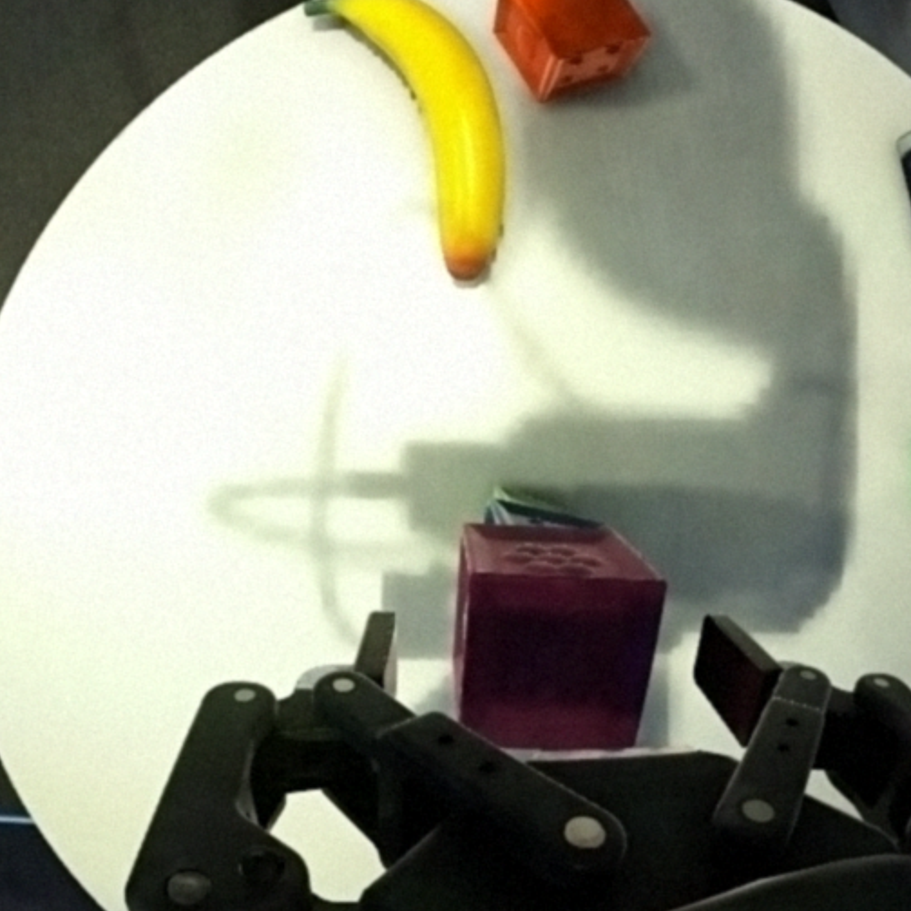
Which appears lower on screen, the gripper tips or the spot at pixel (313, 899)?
The spot at pixel (313, 899).
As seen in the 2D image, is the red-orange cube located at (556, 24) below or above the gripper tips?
Above.
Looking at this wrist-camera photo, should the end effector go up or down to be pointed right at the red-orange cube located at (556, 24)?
Up.
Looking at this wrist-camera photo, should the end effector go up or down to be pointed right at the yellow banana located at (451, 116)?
Up.
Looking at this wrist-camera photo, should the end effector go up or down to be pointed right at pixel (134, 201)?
Up.
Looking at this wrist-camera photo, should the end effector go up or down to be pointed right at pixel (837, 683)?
Down.
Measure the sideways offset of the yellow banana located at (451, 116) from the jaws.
2.5 cm to the left.
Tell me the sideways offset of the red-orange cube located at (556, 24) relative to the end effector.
2.3 cm to the right.
